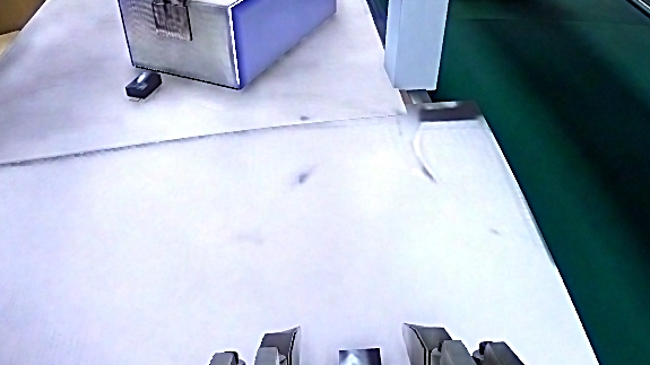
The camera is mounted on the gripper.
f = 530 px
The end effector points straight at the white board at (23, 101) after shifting 29.5 cm to the left and 14.3 cm up.
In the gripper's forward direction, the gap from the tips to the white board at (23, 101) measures 21.6 cm.
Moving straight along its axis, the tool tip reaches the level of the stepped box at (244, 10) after 17.1 cm.
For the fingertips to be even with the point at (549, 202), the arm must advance 12.1 cm.
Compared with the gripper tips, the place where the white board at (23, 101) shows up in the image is higher.
